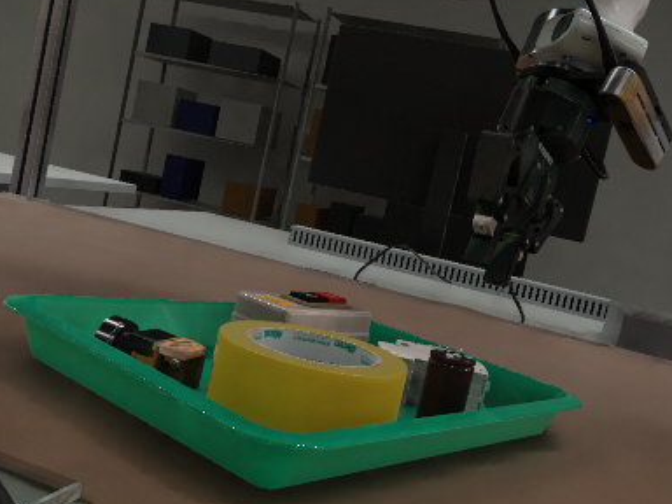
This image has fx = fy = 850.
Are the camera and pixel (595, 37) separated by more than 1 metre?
no
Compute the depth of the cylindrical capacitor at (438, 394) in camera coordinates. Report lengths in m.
0.541 metres
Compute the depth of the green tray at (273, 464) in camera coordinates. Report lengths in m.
0.392 metres
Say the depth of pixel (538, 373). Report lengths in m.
0.850 metres
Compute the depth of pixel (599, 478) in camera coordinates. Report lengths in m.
0.537 metres
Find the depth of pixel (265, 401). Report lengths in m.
0.444 metres
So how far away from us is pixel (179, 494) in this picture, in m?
0.375 metres
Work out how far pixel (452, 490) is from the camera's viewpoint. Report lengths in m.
0.456 metres
